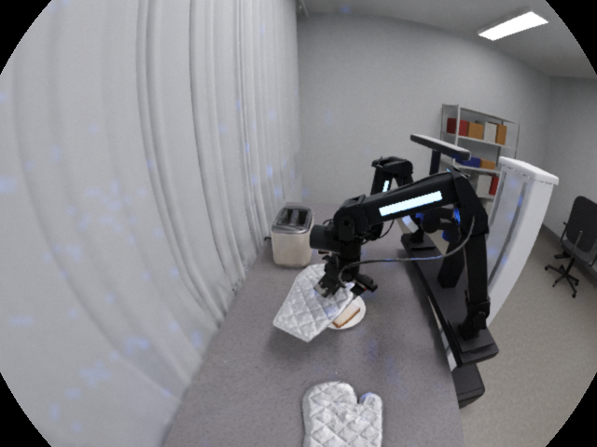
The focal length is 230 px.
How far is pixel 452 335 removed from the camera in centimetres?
49.1

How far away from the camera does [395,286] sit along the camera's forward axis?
0.83 meters

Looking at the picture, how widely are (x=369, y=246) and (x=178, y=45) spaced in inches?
43.14

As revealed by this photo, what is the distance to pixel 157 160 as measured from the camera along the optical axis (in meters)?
0.42

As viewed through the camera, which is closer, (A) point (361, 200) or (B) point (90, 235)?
(B) point (90, 235)

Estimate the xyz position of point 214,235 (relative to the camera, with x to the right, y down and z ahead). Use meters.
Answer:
(-0.262, 0.036, 0.681)

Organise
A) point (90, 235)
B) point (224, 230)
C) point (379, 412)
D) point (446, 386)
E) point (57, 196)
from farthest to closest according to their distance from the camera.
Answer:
point (224, 230) > point (446, 386) > point (379, 412) > point (90, 235) > point (57, 196)

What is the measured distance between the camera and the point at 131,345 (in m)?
0.33

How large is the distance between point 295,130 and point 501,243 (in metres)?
1.82

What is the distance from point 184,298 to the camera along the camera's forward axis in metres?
0.51

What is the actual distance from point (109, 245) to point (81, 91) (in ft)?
0.83

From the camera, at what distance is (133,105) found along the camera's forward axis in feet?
1.01

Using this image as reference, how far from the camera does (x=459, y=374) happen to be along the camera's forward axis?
2.766ft

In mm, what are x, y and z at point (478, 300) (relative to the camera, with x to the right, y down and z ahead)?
(413, 177, 394)

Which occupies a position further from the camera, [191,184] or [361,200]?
[191,184]

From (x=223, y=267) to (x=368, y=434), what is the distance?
66.7 centimetres

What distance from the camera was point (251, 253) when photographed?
0.99 meters
